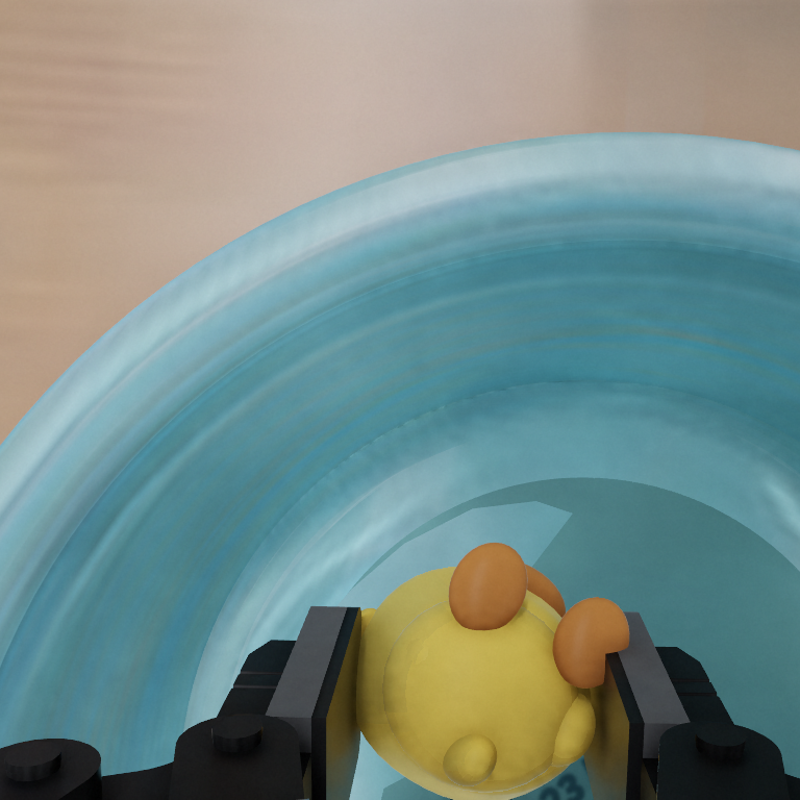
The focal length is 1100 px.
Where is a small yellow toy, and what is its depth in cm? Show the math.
Position in the image: (471, 667)
Endpoints: (418, 784), (534, 568)
Size in pixels = sqrt((534 - 418)^2 + (784 - 568)^2) = 245 px
Actual size ≈ 3.2 cm
Depth = focal length * actual size / size in pixels = 1100 * 3.2 / 245 = 14.4 cm
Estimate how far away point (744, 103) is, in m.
0.262
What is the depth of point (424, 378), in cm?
22.5
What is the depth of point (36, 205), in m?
0.261
